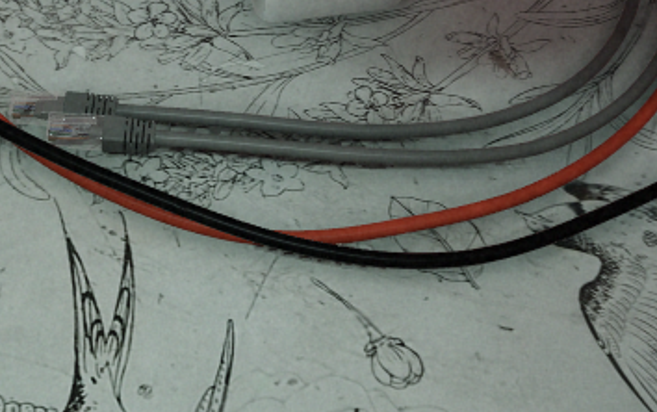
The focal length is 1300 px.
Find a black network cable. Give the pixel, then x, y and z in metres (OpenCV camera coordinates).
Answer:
[418,260], at (0.033, 0.020, 0.488)

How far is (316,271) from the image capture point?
48.8 cm

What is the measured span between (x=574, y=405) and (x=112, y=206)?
18.6 centimetres

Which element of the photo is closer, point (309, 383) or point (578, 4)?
point (309, 383)

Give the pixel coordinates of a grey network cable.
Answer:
(99, 136)

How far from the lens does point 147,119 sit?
1.674 feet

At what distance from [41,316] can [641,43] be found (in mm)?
295

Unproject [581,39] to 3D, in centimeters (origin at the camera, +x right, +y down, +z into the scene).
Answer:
(11.2, -7.3, 58.4)

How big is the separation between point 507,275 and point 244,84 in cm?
13.5

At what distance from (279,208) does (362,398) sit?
0.09 m

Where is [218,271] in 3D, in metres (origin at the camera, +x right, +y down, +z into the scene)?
(-0.041, 0.025, 0.482)

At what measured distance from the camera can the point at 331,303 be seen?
0.48 metres

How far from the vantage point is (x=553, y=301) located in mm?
495

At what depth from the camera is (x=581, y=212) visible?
524mm

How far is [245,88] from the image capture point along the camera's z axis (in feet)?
1.77

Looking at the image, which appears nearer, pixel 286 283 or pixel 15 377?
pixel 15 377

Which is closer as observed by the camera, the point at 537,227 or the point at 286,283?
the point at 286,283

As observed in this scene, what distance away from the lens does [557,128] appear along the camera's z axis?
1.803 ft

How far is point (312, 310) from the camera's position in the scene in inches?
18.79
